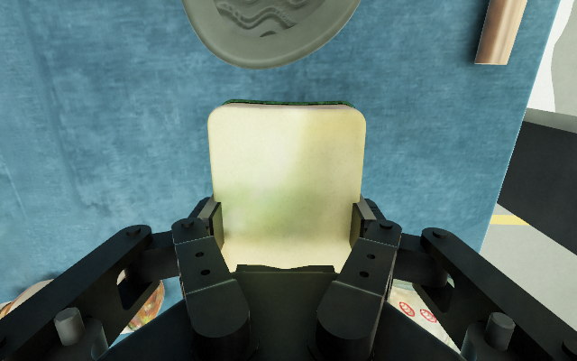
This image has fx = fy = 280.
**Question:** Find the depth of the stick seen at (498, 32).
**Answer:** 219 mm

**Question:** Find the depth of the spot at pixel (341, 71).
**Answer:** 249 mm

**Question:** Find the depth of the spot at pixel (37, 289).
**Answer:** 305 mm

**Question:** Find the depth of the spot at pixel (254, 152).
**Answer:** 124 mm

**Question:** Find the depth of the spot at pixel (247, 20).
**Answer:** 149 mm

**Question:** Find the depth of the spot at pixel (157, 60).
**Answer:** 244 mm

